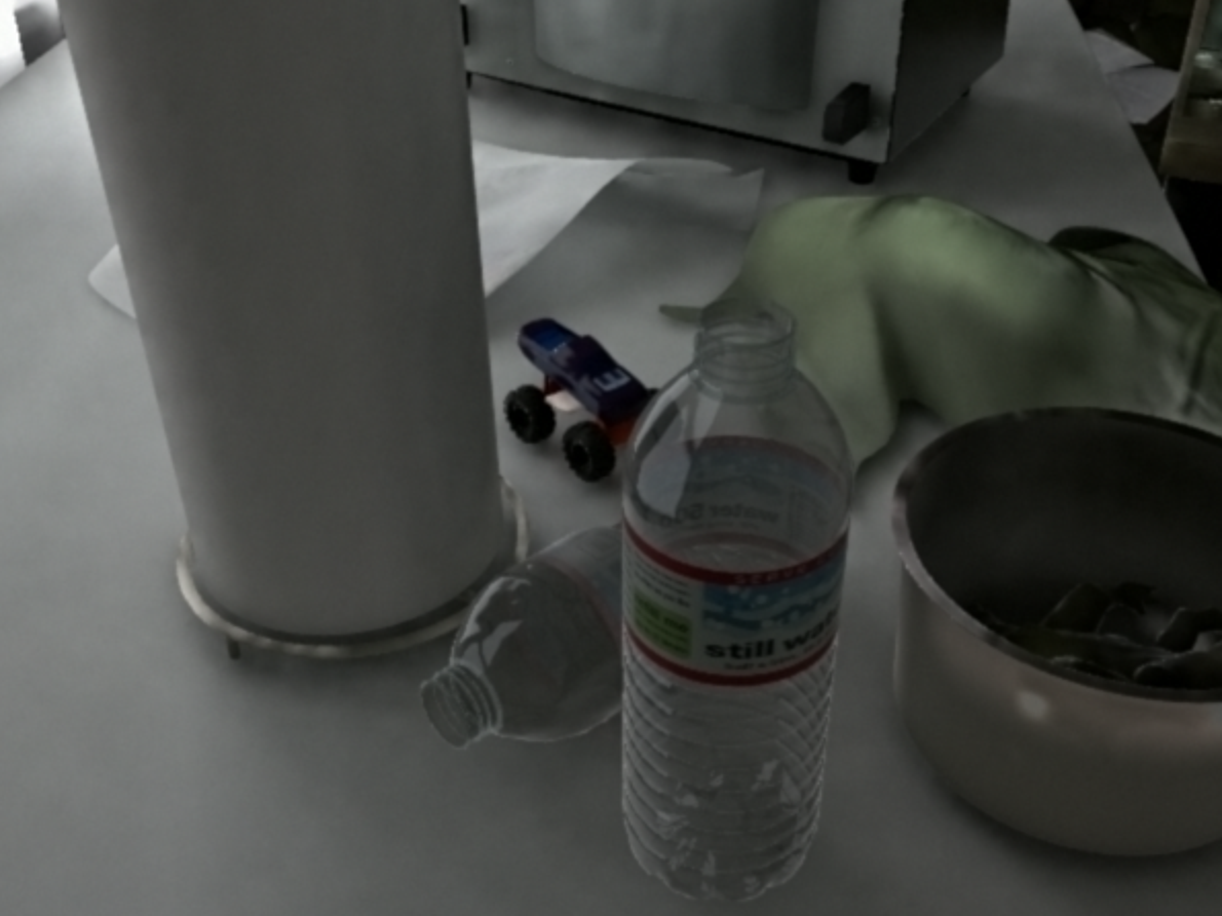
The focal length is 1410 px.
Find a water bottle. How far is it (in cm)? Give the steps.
Location: (705, 475)
Edge pixels: (622, 598), (842, 598)
Size in the image = 842 − 622 = 220 px
Physical size ≈ 6.0 cm
Distance = focal length × physical size / size in the image = 1410 × 6.0 / 220 = 38.5 cm
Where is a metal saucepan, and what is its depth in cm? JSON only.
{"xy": [1124, 758], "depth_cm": 42.5}
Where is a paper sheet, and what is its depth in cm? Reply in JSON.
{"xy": [512, 189], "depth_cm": 82.9}
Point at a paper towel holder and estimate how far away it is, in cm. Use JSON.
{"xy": [378, 647], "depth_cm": 51.2}
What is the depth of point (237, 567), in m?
0.508
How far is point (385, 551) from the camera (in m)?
0.502
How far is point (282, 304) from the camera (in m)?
0.437
